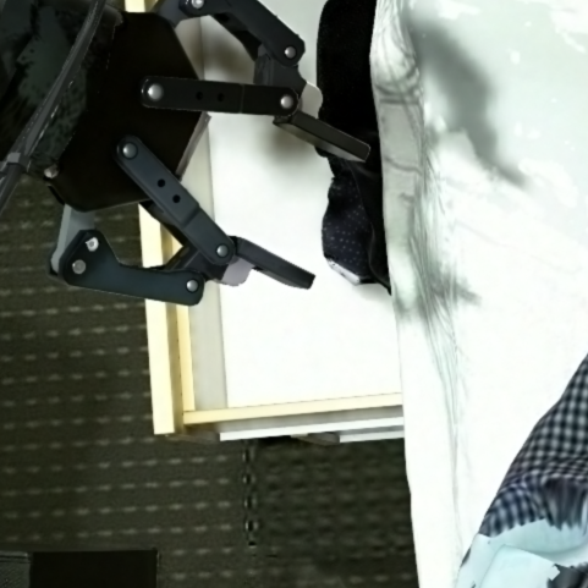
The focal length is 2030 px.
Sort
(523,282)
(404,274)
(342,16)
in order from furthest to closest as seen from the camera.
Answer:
(342,16) → (404,274) → (523,282)

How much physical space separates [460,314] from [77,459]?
1266 millimetres

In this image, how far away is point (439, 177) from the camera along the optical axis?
1.095 m

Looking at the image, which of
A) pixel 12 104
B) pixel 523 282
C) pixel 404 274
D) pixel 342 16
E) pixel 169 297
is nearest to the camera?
pixel 12 104

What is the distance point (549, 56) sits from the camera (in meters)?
1.056

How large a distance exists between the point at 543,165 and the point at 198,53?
0.953 metres

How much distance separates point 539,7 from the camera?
3.467ft

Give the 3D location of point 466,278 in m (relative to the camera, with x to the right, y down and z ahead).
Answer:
(0.091, -0.008, 1.072)

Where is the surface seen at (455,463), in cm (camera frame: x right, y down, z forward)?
(8.5, 9.0, 107.0)

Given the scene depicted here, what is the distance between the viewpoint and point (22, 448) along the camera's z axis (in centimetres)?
229.5

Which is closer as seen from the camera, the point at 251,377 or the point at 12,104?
the point at 12,104

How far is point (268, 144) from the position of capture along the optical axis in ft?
6.457

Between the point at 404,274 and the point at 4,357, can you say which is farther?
the point at 4,357

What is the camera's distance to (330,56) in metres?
1.888

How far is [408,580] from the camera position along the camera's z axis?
2.200 metres

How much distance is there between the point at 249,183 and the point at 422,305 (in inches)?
33.21

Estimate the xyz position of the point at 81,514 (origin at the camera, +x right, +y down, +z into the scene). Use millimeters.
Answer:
(-239, 248, 2273)

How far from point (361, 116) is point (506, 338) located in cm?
84.6

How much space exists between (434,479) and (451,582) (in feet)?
0.189

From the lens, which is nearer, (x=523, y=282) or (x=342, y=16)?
(x=523, y=282)

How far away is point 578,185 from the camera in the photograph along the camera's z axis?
1046 millimetres

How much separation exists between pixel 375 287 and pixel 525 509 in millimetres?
963

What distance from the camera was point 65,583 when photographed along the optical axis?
190.3 cm
